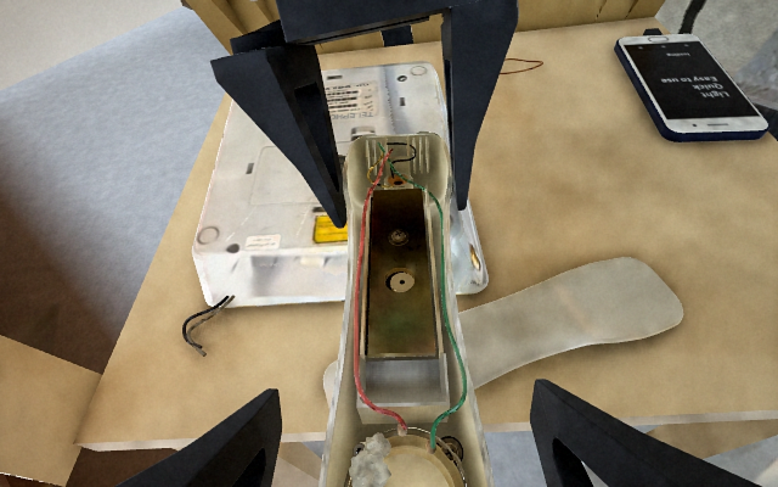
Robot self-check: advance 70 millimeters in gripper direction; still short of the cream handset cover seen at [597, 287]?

Yes.

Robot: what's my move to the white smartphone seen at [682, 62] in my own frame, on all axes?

Right 253 millimeters, up 107 millimeters, forward 299 millimeters.

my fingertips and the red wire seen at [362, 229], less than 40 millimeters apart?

No.

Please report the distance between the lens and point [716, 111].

315 millimeters.

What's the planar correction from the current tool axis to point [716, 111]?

Right 250 millimeters, up 68 millimeters.

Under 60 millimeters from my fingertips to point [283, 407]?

No.

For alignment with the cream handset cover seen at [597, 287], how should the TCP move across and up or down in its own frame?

Right 110 millimeters, down 20 millimeters.

